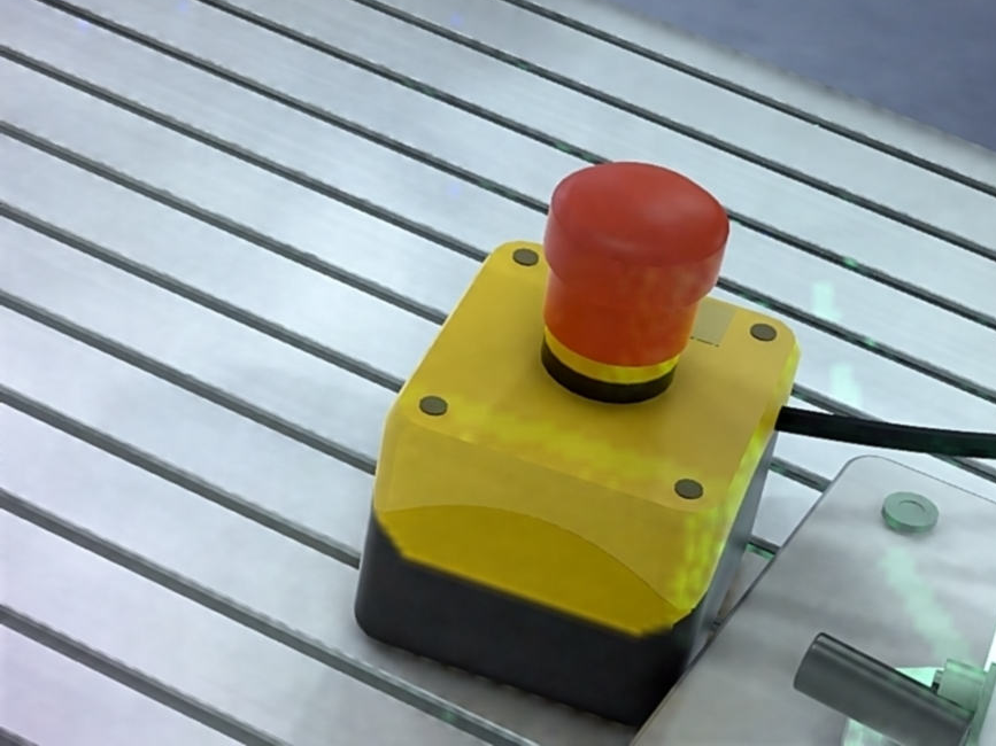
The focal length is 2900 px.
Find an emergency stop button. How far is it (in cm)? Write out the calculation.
Pixel: (637, 484)
Edge pixels: (498, 681), (671, 169)
Size in pixels = sqrt((671 - 498)^2 + (681 - 169)^2) = 540 px
Physical size: about 11.6 cm
Distance from the camera = focal length * physical size / size in pixels = 2900 * 11.6 / 540 = 62.3 cm
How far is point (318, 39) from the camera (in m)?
0.825
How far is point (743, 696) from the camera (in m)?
0.600
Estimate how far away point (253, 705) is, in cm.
60.9
